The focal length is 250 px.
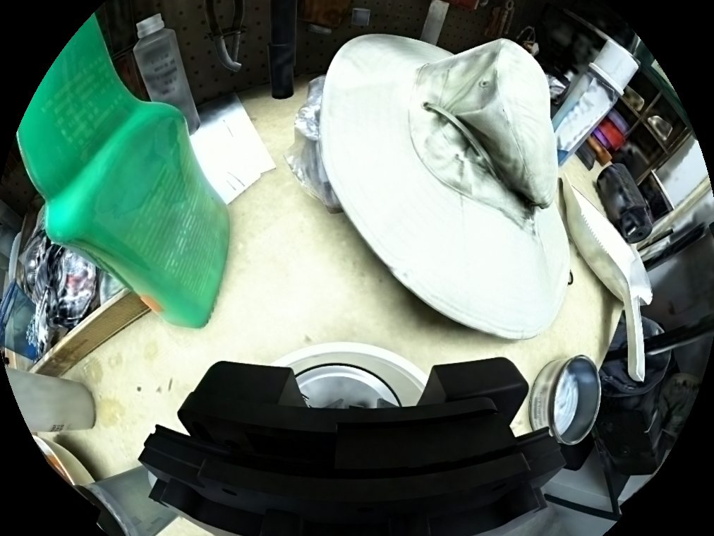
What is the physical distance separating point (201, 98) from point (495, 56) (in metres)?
0.39

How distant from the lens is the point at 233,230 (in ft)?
0.67

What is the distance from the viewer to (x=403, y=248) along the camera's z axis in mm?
153

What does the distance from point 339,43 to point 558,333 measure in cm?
52.8

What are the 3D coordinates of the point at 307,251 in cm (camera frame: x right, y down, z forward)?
(-4.1, -1.3, 20.4)

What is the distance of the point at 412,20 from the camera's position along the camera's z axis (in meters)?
0.31

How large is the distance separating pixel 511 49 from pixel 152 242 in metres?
0.30

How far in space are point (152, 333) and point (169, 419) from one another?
0.235ft

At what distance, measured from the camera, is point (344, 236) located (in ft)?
0.70

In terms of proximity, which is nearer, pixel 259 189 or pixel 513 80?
pixel 513 80

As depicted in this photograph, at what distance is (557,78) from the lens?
41.4 centimetres

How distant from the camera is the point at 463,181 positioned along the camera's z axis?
179mm

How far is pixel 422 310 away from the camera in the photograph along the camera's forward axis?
19.6cm

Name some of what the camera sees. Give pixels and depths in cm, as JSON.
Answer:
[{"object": "metal tin dish", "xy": [571, 379], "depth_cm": 18.1}, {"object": "beige wide brim hat", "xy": [442, 172], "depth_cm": 18.2}, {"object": "white dustpan", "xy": [631, 282], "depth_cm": 25.2}, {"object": "green spray bottle", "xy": [108, 148], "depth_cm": 5.5}, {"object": "grey bottle", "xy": [154, 71], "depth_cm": 14.4}]

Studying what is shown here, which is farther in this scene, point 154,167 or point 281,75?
point 281,75

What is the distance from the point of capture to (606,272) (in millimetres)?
215

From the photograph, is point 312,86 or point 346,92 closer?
point 346,92

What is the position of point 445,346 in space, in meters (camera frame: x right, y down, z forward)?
(0.071, 0.063, 0.186)
